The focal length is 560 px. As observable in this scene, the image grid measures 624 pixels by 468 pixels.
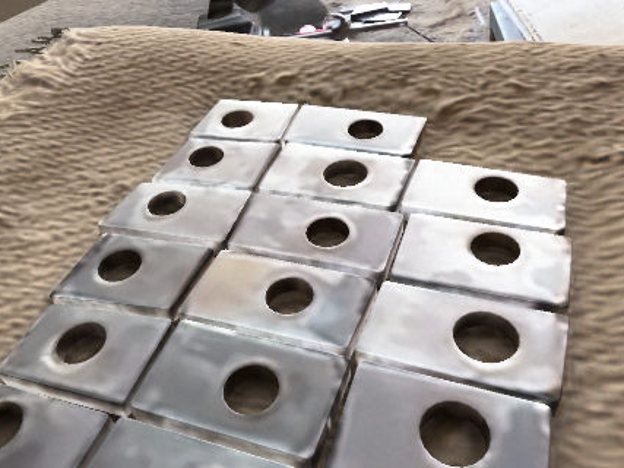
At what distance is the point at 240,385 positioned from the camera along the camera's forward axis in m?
0.12

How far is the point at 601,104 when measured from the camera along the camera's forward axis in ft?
0.58

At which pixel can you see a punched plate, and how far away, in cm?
[295,173], 16.8 cm

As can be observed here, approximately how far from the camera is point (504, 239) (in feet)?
0.47

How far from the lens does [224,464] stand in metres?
0.10

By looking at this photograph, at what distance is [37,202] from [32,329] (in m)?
0.06

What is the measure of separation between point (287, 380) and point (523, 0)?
3.599ft

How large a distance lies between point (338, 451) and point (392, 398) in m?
0.01

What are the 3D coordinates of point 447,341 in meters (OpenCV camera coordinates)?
(0.029, 0.023, 0.119)

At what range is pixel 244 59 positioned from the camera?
0.729ft

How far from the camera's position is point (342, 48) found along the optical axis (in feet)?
0.72

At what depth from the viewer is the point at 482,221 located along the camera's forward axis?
14.7cm

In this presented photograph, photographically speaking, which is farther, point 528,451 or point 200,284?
point 200,284

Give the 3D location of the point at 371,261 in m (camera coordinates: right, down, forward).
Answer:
(0.015, 0.007, 0.138)

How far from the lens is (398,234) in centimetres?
14.6

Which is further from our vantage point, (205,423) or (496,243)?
(496,243)

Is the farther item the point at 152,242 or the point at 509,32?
the point at 509,32

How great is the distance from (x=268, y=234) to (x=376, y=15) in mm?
1401
